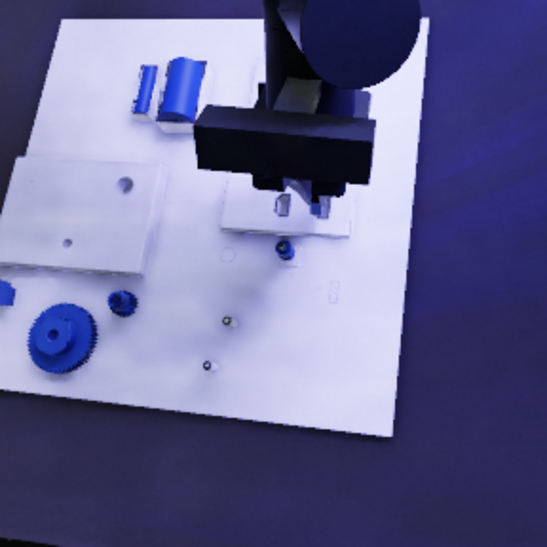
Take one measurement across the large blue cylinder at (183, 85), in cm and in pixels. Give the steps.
Real span ≈ 5.8 cm
Opposite edges: (176, 119), (189, 59)
Span in pixels = √((189 − 176)² + (119 − 59)²) = 61 px
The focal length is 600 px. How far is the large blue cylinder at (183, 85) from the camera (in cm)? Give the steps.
Distance = focal length × real span / span in pixels = 600 × 5.8 / 61 = 57.0 cm
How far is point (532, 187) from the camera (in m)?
0.512
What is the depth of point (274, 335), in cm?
50.6
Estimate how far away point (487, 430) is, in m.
0.466
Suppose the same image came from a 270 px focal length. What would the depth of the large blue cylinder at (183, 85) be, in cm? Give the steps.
Distance = focal length × real span / span in pixels = 270 × 5.8 / 61 = 25.7 cm
